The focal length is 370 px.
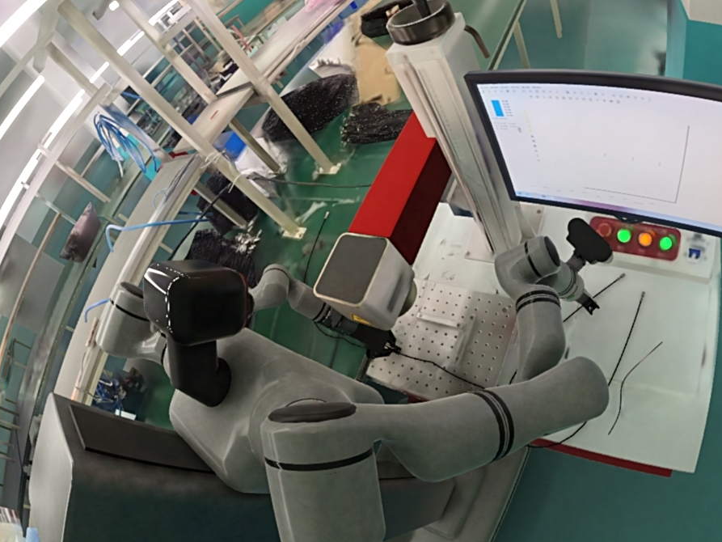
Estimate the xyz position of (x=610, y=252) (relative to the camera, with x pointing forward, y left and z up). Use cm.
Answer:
(48.9, -39.0, 3.1)

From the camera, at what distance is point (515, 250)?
0.474 meters

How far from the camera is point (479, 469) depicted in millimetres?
988

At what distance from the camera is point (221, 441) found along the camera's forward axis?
0.371 metres

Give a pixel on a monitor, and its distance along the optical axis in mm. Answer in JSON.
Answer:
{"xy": [608, 156], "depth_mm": 436}

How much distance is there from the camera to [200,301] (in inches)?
13.30

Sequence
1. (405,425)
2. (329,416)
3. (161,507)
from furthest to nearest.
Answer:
(161,507) → (405,425) → (329,416)

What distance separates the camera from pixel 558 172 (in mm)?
530

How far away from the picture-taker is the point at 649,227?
62.9 centimetres

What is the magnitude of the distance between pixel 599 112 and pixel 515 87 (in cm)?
12.1

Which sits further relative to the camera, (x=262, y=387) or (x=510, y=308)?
(x=510, y=308)

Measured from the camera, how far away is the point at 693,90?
0.853 ft

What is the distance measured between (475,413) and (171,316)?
0.956 feet

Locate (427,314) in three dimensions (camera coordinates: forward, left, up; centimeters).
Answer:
(87.3, -15.8, -10.4)

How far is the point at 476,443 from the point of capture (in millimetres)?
260

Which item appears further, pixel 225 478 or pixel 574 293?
pixel 574 293

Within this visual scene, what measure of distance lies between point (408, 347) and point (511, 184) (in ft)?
1.452

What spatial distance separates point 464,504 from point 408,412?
962mm
